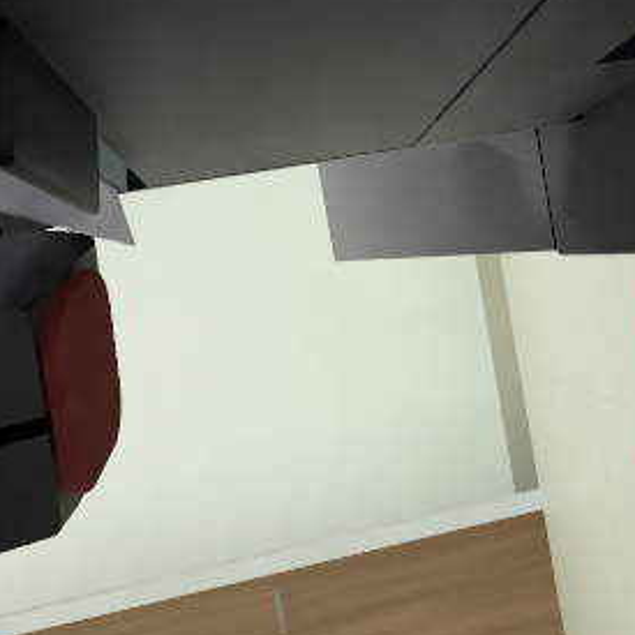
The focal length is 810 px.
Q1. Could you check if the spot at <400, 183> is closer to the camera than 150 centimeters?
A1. Yes

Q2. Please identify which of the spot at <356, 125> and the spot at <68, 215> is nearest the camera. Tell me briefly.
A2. Should be the spot at <68, 215>.

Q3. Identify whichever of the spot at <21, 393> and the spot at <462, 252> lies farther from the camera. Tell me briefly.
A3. Probably the spot at <462, 252>.

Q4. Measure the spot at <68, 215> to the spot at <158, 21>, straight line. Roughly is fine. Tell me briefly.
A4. Estimated: 5 centimeters.

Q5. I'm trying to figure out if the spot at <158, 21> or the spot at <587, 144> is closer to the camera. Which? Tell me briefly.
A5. The spot at <158, 21>.

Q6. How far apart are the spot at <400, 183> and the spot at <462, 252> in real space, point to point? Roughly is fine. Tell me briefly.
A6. Approximately 20 centimeters.

